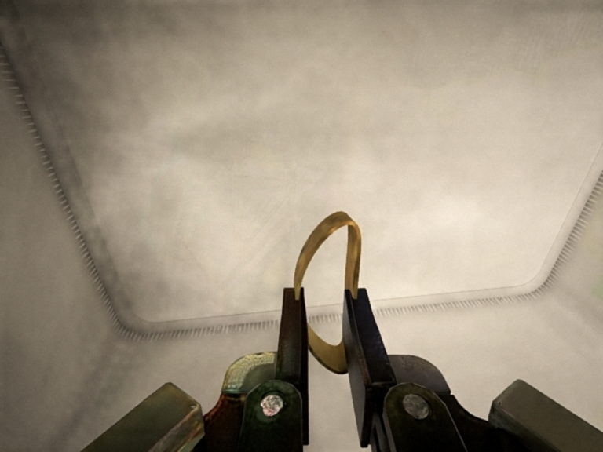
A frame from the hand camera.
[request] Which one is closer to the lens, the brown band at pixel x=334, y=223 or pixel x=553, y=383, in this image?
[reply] brown band at pixel x=334, y=223
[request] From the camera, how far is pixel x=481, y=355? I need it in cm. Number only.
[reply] 21.5
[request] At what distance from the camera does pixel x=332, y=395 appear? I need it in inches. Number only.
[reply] 7.6
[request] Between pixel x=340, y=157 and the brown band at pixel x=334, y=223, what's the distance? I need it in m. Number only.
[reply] 0.103
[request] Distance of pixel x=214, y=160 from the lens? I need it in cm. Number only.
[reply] 17.3
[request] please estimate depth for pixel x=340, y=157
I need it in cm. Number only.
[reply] 18.1
